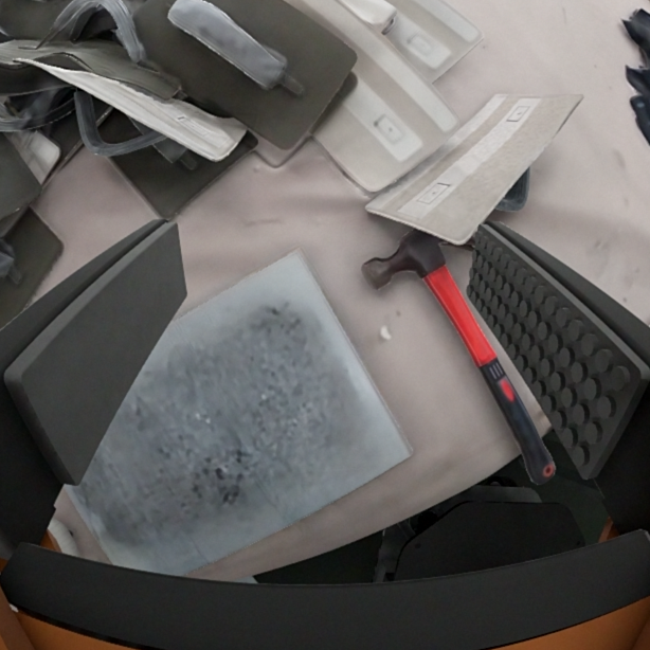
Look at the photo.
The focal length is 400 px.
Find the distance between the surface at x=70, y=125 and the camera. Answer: Looks like 33.5 cm.
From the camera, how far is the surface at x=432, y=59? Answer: 35.5 cm.
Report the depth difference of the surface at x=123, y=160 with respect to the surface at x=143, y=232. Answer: It's 27.1 cm farther away.
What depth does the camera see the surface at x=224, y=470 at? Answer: That's 31.1 cm.
